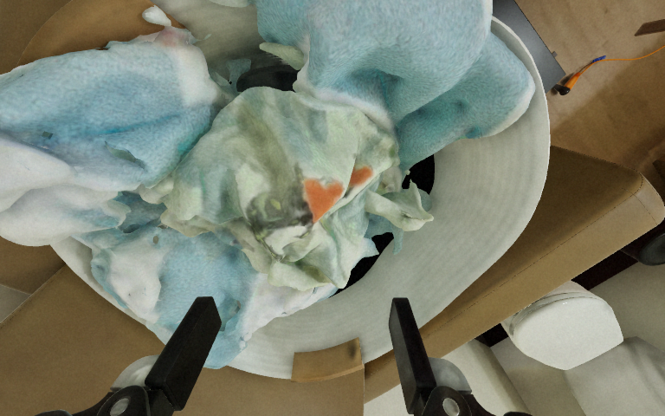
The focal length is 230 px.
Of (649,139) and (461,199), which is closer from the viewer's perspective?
(461,199)

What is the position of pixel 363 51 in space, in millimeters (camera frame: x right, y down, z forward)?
(16, -80, 118)

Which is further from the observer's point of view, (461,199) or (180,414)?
(180,414)

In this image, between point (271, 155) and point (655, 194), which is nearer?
point (271, 155)

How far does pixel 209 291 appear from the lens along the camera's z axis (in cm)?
24.4

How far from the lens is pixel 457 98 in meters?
0.17

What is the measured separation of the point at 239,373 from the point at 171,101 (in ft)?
1.27

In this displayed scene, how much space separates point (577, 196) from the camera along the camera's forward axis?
1.156 ft

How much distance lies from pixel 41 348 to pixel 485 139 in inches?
20.84

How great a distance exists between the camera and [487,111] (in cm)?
15.4

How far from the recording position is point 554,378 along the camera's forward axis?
1212 millimetres

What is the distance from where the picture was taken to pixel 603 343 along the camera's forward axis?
0.92m

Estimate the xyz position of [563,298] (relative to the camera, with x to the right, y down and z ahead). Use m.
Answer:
(0.815, 0.320, 0.816)

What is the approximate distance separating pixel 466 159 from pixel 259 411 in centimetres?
45.1

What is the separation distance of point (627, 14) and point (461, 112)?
122.9 centimetres

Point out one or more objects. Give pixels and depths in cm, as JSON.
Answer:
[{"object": "pale green cloth", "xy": [245, 181], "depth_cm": 15.4}]

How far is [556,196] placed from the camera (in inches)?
14.79

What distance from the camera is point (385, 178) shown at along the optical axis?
0.28 m
